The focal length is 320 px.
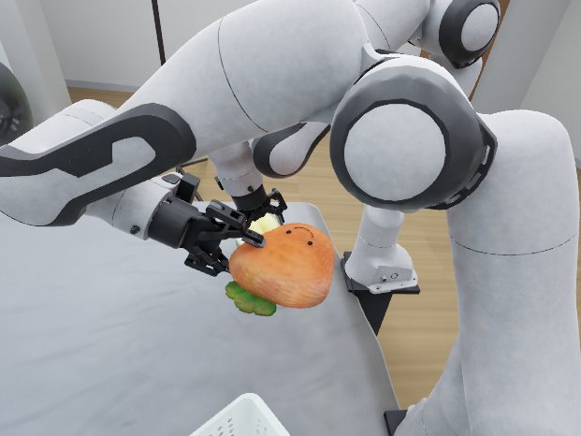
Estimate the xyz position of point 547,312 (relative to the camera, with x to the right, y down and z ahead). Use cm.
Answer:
(23.7, 8.7, 27.2)

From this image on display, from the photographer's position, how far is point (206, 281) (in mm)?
917

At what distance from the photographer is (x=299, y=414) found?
624mm

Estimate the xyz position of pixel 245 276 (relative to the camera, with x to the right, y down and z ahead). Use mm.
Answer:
(-67, 90, 489)

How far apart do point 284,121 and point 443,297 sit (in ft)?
5.464

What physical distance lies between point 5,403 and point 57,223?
1.635ft

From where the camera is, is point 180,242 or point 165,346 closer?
point 180,242

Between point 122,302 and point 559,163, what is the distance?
0.908 m

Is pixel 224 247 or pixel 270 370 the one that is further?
pixel 224 247

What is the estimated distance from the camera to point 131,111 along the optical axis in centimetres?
29.1

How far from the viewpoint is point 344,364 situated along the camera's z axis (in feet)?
2.354

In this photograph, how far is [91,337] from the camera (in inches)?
29.40

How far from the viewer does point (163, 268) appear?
95.2cm

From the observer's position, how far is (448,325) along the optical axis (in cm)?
149.7

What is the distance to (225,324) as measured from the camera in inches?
31.21

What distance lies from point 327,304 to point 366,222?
24.9 centimetres

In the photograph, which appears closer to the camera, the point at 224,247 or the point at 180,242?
the point at 180,242
